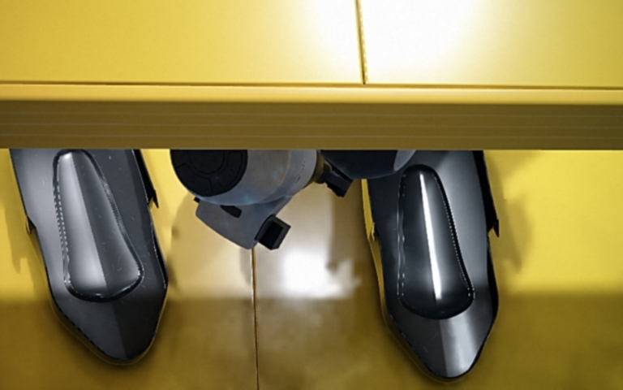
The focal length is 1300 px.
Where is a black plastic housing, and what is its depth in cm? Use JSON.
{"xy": [82, 217], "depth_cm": 144.6}
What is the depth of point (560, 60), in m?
0.74
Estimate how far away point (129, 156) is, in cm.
148.4
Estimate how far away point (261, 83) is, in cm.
71.3
